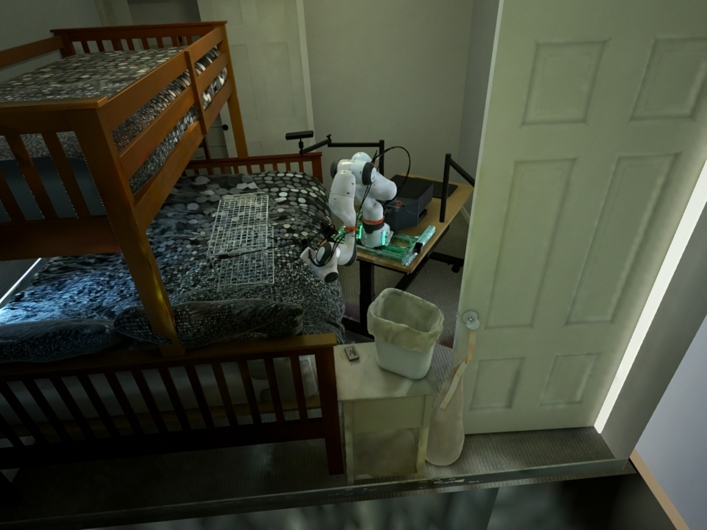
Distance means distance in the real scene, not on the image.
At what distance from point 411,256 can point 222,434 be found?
1282 millimetres

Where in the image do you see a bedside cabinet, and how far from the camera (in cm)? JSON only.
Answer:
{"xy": [378, 394], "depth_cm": 171.3}

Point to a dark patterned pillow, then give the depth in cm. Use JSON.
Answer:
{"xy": [202, 332], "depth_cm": 159.2}

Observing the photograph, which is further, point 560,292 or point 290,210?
point 290,210

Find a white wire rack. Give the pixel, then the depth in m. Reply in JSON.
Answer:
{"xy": [241, 287], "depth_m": 1.954}

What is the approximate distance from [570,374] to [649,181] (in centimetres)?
97.9

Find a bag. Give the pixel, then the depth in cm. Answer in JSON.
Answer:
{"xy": [449, 418], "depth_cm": 199.4}

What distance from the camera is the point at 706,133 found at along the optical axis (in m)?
1.471

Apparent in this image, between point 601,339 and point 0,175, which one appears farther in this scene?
point 601,339

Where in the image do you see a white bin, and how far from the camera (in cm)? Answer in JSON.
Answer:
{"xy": [415, 324], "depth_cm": 180.5}

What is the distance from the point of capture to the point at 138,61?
2.490 m

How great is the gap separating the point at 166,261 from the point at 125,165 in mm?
1217

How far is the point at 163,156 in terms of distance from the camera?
1.674 meters

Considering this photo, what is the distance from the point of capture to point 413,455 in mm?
2121

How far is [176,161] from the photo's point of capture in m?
1.768

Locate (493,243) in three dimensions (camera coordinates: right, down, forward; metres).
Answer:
(0.530, -0.081, 1.668)

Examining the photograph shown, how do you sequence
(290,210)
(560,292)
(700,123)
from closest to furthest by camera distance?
(700,123)
(560,292)
(290,210)

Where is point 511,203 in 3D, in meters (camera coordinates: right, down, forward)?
(0.570, -0.222, 1.586)

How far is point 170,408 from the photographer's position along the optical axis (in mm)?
1873

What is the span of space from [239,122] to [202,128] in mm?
1086

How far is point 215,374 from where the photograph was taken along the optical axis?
172.4 centimetres

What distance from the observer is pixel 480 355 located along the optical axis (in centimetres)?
199.7
